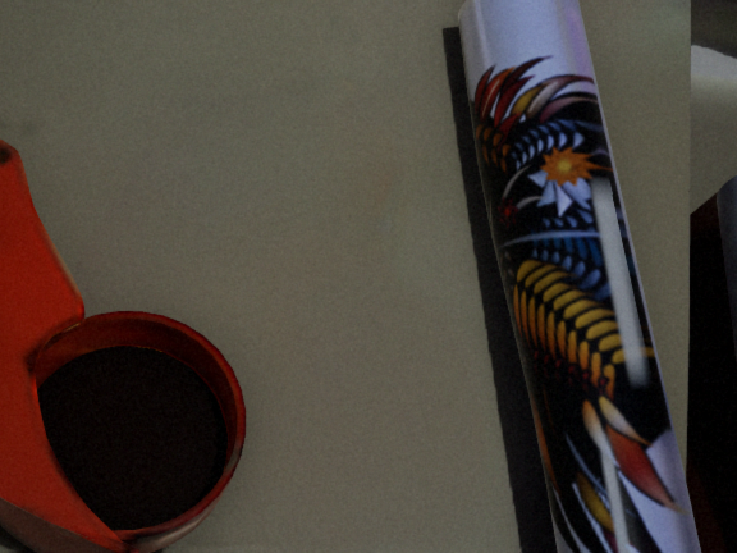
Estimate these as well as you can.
1. ok so the surface at (64, 150) and the surface at (142, 417), which one is further away from the camera in this shot
the surface at (64, 150)
2. For my depth test, please say which of the surface at (476, 35) and the surface at (65, 394) is the farther object.
the surface at (476, 35)
3. 25 centimeters — is the surface at (218, 420) closer than that to the camera?
no
4. Does the gap between the lens and the white printed roll at (581, 254) exceed 70 centimeters?
no
5. Is the surface at (183, 191) nearer than 80 centimeters to the camera or not?
yes
6. What's the z-distance of the surface at (717, 360) from the camera in centimetres?
49.6 centimeters
7. Roughly how far is the surface at (183, 191) from the white printed roll at (581, 254) in the actual scene in centimetres?
15.5 centimeters
